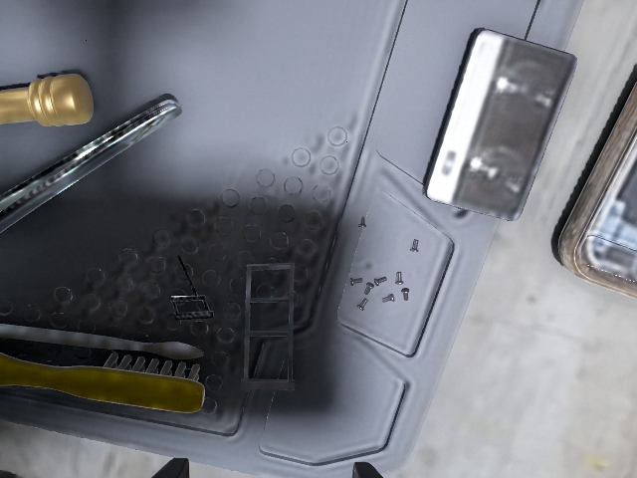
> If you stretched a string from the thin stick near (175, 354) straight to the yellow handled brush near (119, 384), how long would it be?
about 1.9 cm
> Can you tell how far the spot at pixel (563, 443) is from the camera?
about 19.9 cm
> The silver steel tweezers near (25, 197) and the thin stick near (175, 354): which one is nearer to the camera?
the silver steel tweezers
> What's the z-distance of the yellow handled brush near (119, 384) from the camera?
about 16.8 cm
